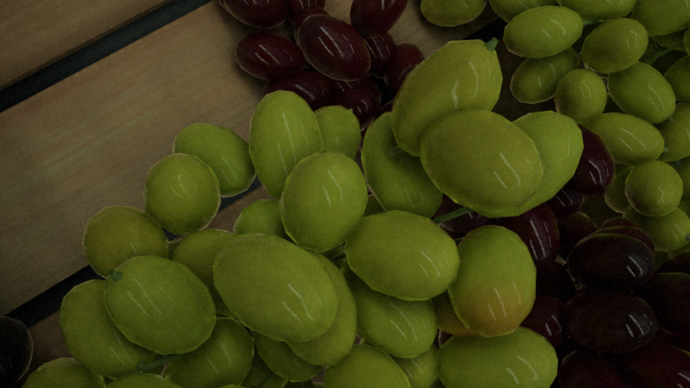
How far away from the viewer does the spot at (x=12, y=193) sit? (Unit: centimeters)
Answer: roughly 24.4 centimeters
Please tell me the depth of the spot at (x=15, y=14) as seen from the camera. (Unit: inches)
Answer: roughly 9.6 inches
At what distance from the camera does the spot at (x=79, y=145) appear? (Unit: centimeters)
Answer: roughly 25.0 centimeters
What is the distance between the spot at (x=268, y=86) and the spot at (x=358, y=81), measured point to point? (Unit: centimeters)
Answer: roughly 3.5 centimeters
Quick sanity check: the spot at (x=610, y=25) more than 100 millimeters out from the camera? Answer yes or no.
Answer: yes
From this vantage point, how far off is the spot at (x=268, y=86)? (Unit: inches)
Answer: roughly 10.1 inches
